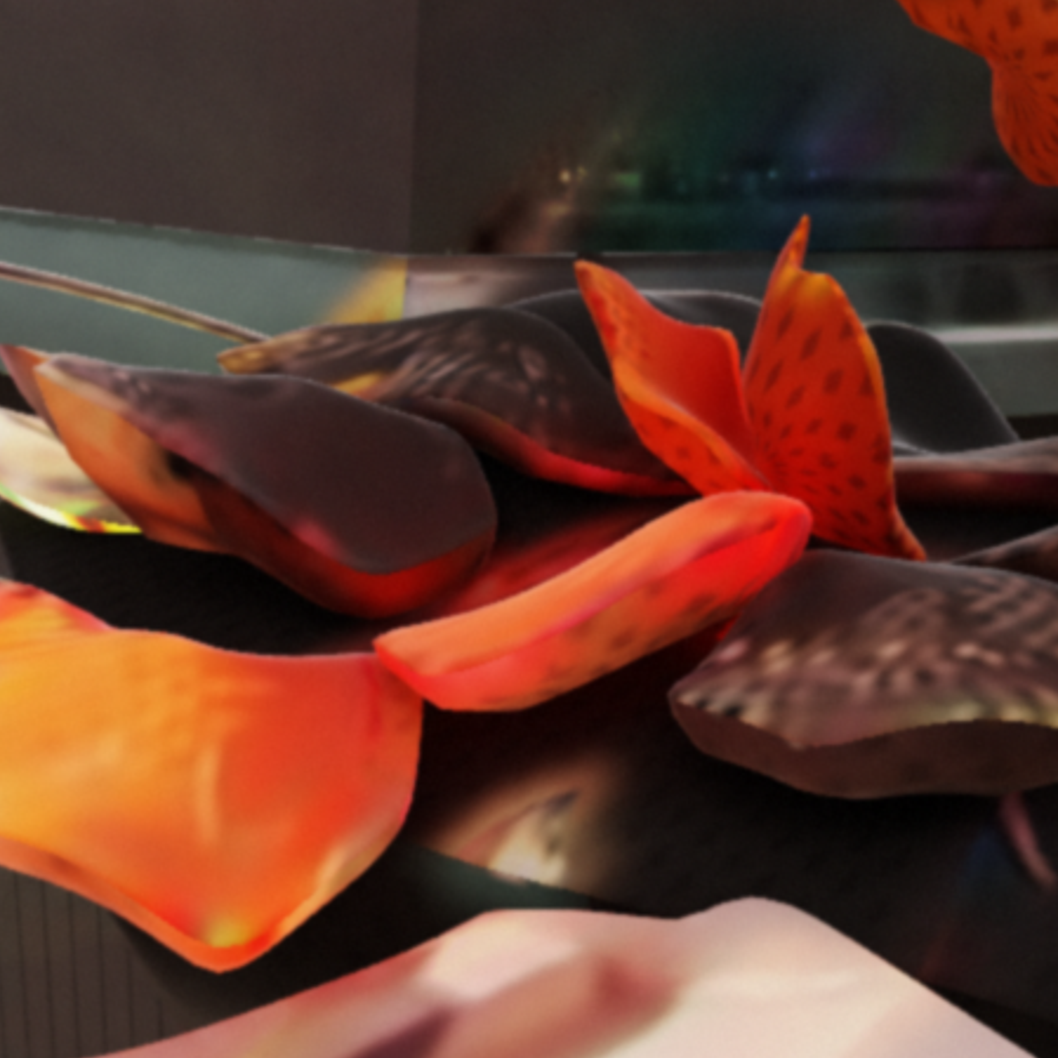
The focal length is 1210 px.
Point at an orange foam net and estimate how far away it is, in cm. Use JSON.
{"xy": [809, 356], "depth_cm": 32.7}
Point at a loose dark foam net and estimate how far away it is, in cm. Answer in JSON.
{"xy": [889, 635], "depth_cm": 28.1}
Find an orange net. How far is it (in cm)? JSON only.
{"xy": [300, 769], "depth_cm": 27.1}
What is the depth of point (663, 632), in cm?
30.6
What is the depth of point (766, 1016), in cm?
23.3
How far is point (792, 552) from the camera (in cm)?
32.3
